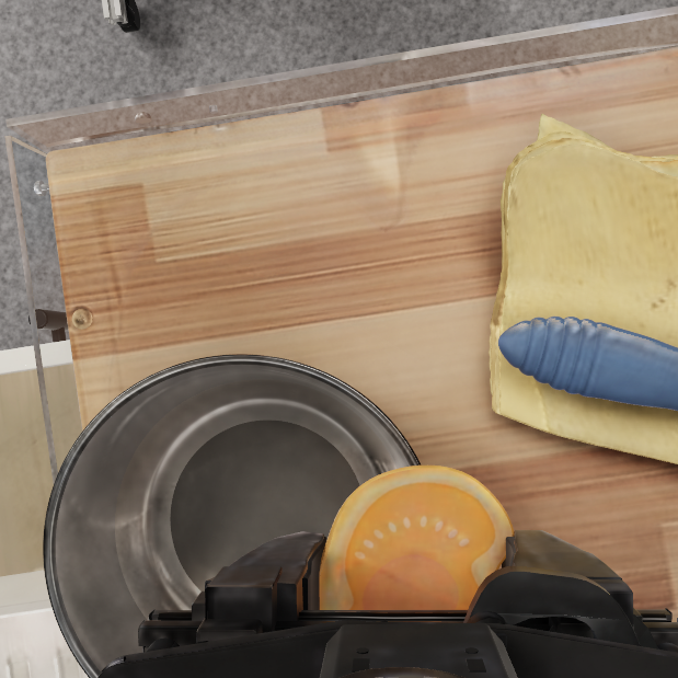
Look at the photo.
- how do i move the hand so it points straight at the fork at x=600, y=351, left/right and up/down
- Right by 6.4 cm / up by 5.5 cm.
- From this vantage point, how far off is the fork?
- 24.3 cm.
